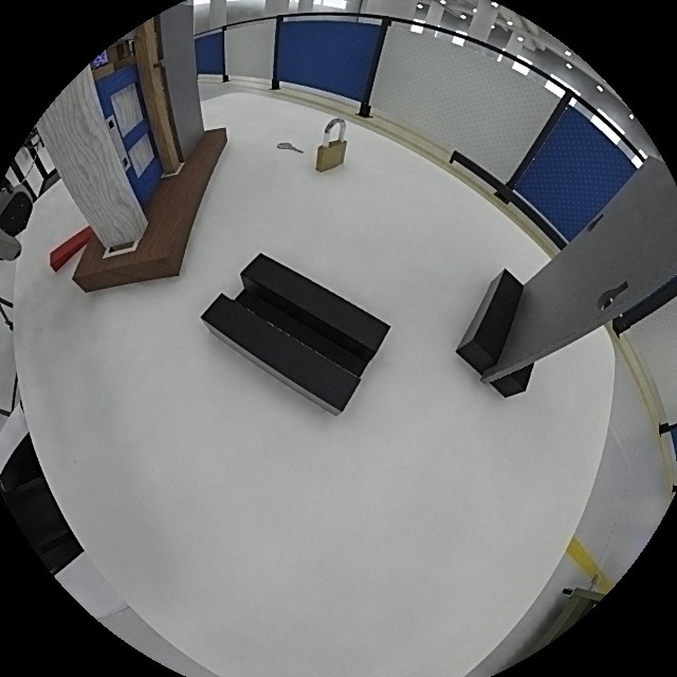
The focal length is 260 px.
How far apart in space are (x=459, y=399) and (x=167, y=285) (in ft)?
0.786

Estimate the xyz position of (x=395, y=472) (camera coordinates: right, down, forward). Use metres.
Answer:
(0.035, 0.083, 0.142)

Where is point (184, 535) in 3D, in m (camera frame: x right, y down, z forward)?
(-0.096, 0.123, 0.105)

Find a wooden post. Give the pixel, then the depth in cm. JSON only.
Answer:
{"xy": [168, 152], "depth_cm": 16.8}

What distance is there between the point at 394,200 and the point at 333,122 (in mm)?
109

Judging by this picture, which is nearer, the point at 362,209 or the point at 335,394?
the point at 335,394

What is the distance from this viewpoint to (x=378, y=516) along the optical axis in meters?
0.129

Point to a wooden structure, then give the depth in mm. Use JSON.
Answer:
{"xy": [200, 152], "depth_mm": 211}

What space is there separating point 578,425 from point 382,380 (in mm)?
230

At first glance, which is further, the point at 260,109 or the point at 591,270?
the point at 260,109

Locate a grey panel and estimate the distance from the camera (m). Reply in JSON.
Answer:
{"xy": [546, 304], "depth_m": 0.135}

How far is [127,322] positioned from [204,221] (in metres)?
0.115

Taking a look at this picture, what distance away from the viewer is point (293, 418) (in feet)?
0.484

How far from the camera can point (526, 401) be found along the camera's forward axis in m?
0.174

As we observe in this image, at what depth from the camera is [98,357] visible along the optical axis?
0.137 metres

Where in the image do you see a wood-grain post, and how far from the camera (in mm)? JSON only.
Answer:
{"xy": [121, 217], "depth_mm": 127}

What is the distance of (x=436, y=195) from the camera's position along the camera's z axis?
26.7cm

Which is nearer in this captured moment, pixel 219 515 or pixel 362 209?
pixel 219 515

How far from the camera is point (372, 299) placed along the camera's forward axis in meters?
0.189

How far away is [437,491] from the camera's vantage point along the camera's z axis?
139mm

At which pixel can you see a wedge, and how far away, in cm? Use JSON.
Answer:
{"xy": [69, 252], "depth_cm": 15.8}

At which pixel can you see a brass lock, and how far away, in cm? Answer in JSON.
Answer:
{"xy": [329, 158], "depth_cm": 23.8}

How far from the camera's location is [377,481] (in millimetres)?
138
